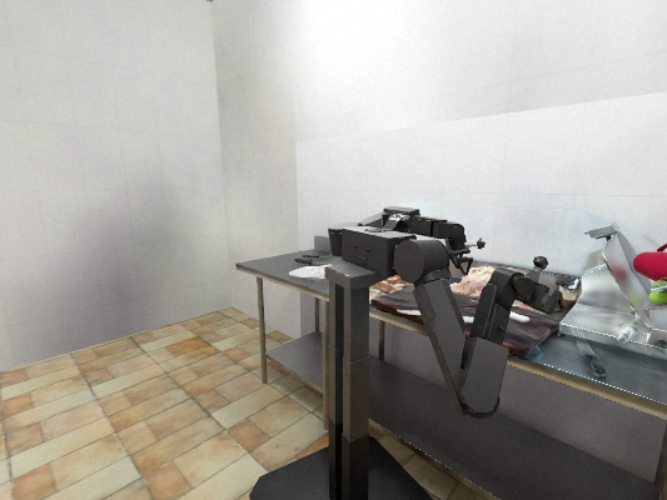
### How far into the scene is the steel meat slicer at (598, 319), counting from the camera? Roughly is fine.
Looks like 120 cm.

### Where along the depth axis is the red portable speaker at (658, 265), counting from the camera? Roughly is fine.
Roughly 103 cm.

### Between the red portable speaker at (658, 265) and the steel meat slicer at (598, 319), what's the distance? Roughly is fine.
That's roughly 27 cm.

### Checking: how far is the black handled knife at (602, 371) from my camera right now? Roughly is fine.
93 cm from the camera.

### What's the distance to the spot at (488, 334) from the camera position? Roughly is fine.
85 cm or so.

### Between the spot at (308, 355) and the spot at (551, 473), which is further from where the shot was taken?
That would be the spot at (308, 355).

